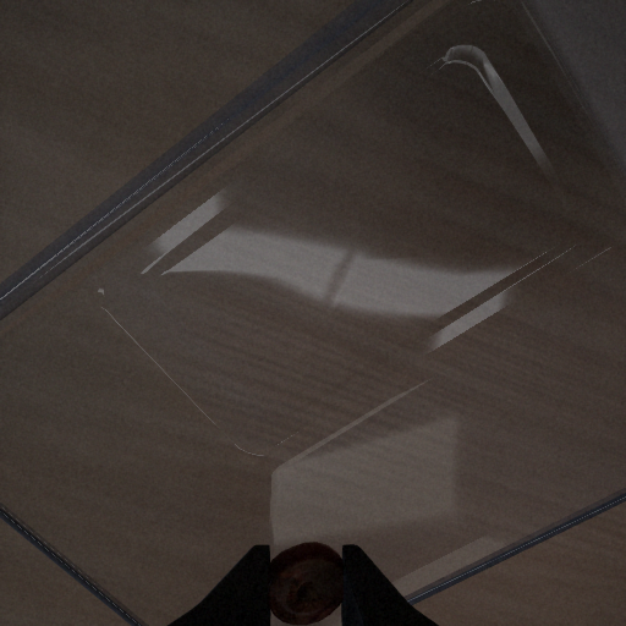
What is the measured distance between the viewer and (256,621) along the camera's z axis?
108 mm

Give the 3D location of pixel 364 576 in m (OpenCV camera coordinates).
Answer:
(0.008, 0.041, 0.113)

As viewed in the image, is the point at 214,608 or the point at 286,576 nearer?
the point at 214,608

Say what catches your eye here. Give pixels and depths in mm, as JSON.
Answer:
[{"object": "date slice", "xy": [298, 569], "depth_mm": 125}]

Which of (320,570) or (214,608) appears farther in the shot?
(320,570)

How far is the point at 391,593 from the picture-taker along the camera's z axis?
105mm

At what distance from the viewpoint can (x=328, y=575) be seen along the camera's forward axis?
0.415 feet

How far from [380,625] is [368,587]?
15mm

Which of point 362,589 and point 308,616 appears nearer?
point 362,589

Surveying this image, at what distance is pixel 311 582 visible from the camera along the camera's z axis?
0.128m

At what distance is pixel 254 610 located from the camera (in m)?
0.106

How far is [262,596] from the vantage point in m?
0.115

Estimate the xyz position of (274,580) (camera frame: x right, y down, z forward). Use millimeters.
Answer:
(-7, 46, 125)

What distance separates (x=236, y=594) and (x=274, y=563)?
2.3 centimetres

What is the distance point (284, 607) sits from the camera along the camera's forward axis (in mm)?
127

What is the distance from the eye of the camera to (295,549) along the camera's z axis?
0.127m
